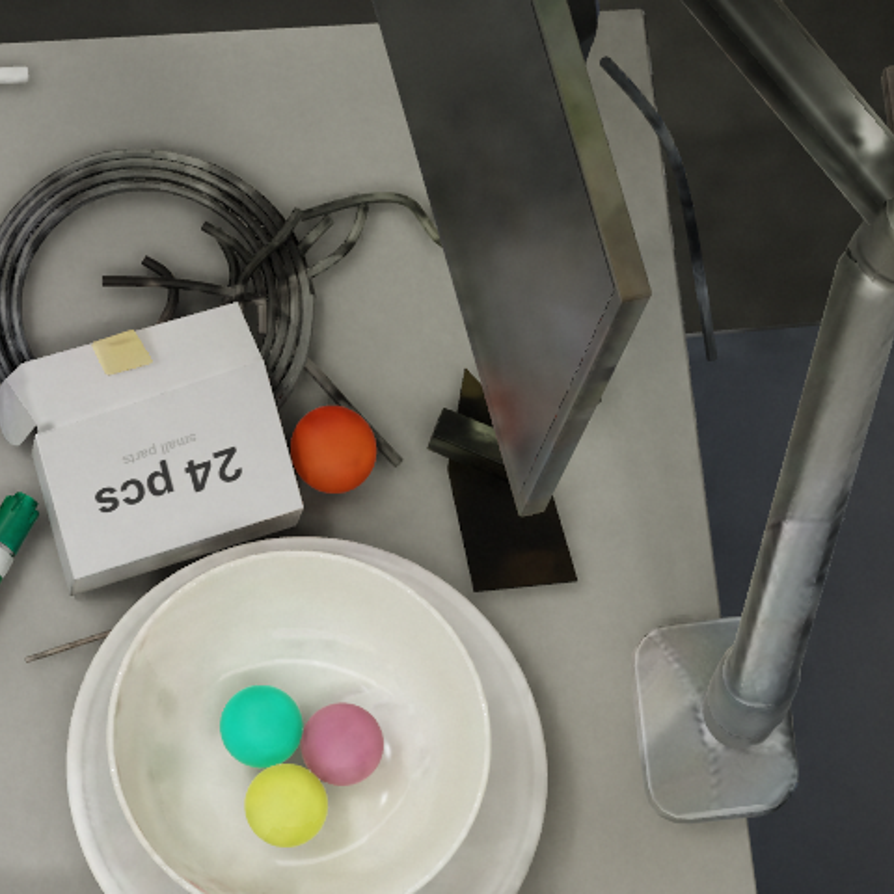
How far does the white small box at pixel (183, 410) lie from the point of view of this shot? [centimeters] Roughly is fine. 226
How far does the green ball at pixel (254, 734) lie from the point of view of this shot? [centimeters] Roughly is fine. 220
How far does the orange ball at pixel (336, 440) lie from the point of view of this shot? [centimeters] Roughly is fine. 227
